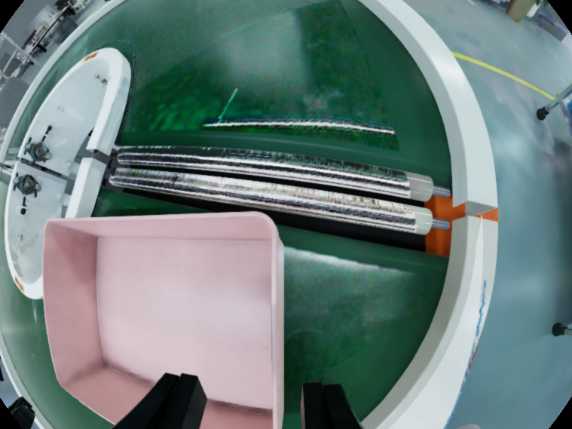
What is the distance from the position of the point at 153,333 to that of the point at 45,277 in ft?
0.550

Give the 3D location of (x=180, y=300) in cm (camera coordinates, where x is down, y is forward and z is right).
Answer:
(10.0, 24.1, -12.3)

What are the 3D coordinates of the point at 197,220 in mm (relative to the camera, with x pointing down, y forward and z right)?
(4, 161, -64)

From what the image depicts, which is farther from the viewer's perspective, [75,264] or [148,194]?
[148,194]

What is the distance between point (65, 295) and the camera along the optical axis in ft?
0.664

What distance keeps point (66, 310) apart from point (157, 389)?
0.300 metres

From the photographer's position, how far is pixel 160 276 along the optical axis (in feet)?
0.819

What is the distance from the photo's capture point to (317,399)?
0.206 ft

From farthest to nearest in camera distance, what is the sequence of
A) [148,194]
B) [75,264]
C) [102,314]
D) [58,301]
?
[148,194]
[102,314]
[75,264]
[58,301]

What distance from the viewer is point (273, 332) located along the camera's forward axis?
132 mm

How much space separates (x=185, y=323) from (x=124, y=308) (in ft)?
0.345

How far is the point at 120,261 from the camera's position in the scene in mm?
262

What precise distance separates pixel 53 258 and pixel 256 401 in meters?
0.315

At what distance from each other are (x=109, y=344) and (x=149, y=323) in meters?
0.109

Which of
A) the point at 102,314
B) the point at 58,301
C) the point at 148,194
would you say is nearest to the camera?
the point at 58,301

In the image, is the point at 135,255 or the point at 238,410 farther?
the point at 135,255

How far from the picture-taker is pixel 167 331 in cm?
23.5

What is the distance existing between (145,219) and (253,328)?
0.153m

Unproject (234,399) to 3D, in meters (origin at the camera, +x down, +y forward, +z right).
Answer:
(0.218, 0.210, -0.060)

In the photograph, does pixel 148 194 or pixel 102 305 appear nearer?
pixel 102 305

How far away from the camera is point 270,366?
215 mm

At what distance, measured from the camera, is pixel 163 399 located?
0.054 metres

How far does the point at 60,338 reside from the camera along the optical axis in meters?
0.176
